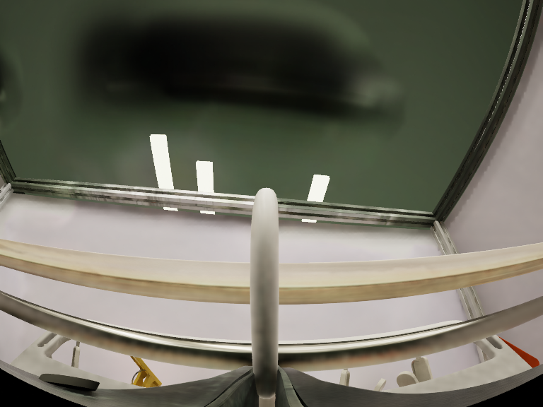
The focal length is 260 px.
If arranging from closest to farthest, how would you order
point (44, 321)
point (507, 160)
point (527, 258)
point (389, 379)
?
point (44, 321), point (527, 258), point (389, 379), point (507, 160)

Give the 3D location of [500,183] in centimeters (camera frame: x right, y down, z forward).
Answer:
(46.7, -4.1, 39.5)

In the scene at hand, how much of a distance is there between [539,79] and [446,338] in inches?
21.07

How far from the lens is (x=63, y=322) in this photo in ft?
0.29

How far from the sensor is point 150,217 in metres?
0.53

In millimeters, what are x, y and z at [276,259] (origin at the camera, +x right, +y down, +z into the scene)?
(1, 12, 58)

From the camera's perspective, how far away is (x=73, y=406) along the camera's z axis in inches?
0.73

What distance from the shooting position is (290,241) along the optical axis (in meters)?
0.53

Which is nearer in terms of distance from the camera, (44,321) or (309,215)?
(44,321)

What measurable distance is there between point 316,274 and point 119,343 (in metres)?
0.10

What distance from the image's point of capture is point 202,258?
47.5 cm

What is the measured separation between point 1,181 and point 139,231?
52.6 centimetres

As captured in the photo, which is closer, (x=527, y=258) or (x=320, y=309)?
(x=527, y=258)

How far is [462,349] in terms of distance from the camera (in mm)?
362

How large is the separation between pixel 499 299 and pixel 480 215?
0.19 metres

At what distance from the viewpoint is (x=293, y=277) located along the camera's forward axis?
12.0cm

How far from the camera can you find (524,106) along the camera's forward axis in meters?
0.32
